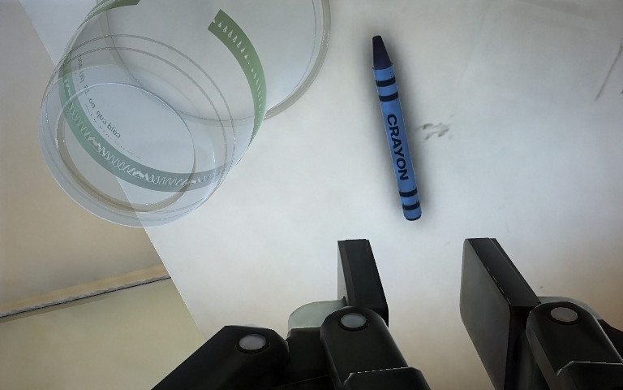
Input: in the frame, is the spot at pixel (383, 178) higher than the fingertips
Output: Yes
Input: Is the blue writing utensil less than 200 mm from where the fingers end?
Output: Yes
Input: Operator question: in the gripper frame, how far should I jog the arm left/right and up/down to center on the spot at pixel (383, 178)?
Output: Right by 13 mm, then down by 21 mm
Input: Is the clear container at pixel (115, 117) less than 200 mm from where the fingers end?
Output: Yes
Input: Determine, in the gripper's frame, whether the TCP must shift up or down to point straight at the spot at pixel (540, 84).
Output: Up
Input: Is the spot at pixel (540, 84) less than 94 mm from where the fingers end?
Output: No
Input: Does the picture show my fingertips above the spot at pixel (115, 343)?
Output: Yes
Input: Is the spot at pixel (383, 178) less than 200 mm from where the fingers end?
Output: Yes
